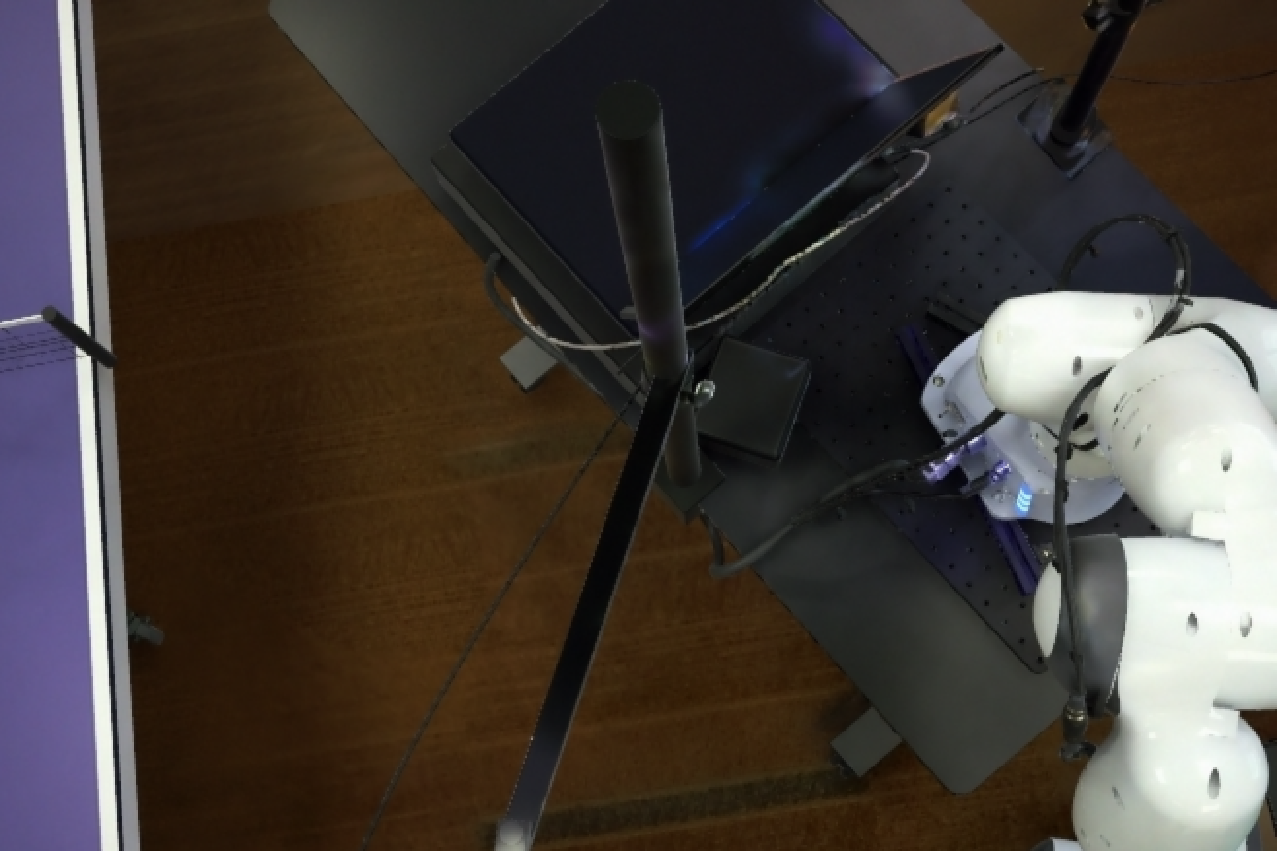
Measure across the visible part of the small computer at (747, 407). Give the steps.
Actual span ~ 11.9 cm
Edge pixels: (731, 456), (767, 348)
Span in the image = sqrt((767 - 731)**2 + (456 - 348)**2) = 114 px
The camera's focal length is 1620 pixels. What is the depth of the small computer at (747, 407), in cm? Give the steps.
Distance from the camera = focal length * actual span / span in the image = 1620 * 11.9 / 114 = 169.1 cm
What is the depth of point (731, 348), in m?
1.693
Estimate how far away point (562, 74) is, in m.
1.675
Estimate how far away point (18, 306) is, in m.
1.954
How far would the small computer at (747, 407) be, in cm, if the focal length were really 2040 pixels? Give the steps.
Distance from the camera = focal length * actual span / span in the image = 2040 * 11.9 / 114 = 212.9 cm
